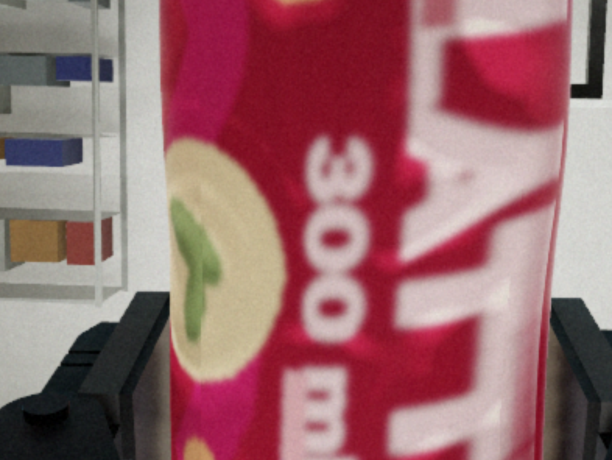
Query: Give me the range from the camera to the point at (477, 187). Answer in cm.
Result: around 11.3cm
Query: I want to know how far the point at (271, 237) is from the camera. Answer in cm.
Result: around 11.4cm
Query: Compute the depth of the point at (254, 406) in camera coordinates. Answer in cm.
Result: around 11.8cm
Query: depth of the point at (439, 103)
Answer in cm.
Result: around 11.0cm
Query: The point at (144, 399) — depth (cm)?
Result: around 12.6cm
